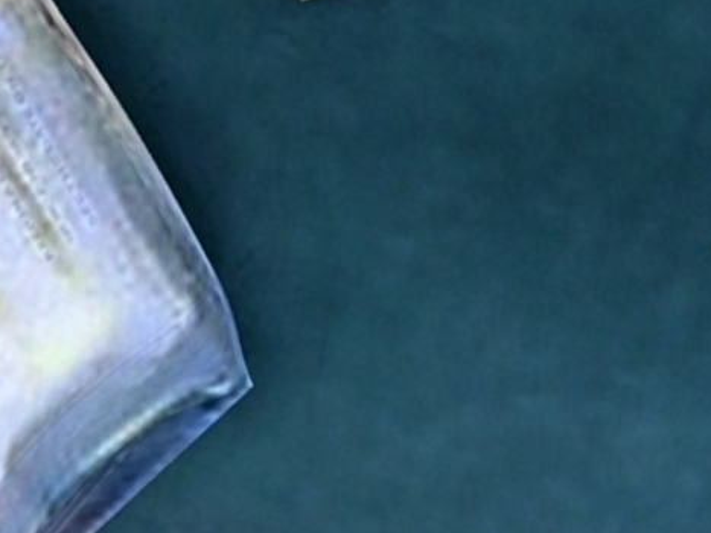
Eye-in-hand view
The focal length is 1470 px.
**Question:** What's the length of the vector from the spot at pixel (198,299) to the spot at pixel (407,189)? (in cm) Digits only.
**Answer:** 7.2

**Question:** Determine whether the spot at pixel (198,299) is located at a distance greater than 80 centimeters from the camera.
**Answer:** No.

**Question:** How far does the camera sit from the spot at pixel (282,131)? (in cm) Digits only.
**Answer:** 38.6

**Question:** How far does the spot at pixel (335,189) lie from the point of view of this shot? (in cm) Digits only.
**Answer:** 39.0

